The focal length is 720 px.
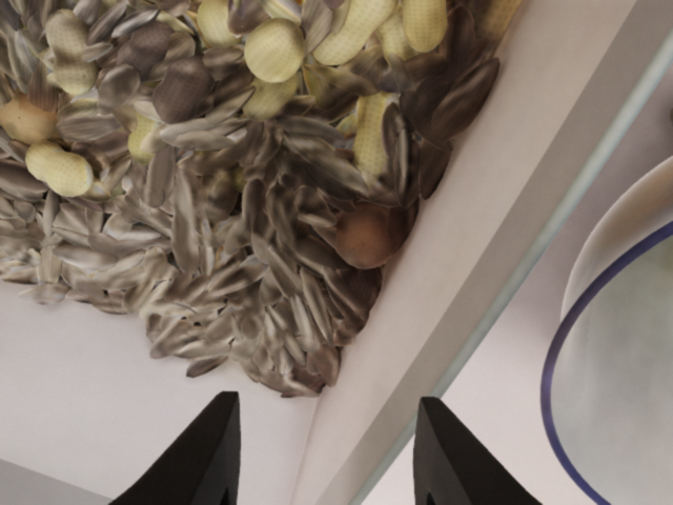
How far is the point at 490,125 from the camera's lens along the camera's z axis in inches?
6.31

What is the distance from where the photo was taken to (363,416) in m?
0.18

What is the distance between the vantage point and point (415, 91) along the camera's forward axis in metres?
0.18

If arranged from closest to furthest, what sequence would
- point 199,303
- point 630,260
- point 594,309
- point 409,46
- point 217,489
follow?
point 217,489
point 630,260
point 409,46
point 594,309
point 199,303

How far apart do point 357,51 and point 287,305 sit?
0.09m

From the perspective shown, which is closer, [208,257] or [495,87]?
[495,87]

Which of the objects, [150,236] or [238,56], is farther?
[150,236]

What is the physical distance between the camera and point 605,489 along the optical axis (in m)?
0.20

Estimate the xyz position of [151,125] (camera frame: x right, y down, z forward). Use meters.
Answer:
(-0.053, -0.036, 0.205)

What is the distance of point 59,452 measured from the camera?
217 mm

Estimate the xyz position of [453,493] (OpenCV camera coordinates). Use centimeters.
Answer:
(1.4, 2.9, 8.7)

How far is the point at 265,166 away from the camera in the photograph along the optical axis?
0.20 meters

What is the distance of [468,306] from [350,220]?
0.08 metres

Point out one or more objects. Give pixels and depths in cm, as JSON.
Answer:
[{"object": "dark brown peanut", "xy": [197, 83], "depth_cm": 18.7}, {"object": "reddish-brown ball", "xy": [373, 231], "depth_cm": 20.6}]

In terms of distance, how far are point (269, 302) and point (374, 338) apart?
1.73 inches

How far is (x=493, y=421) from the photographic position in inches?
11.81

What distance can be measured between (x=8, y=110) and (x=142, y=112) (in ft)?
0.15

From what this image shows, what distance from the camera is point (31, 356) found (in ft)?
0.78
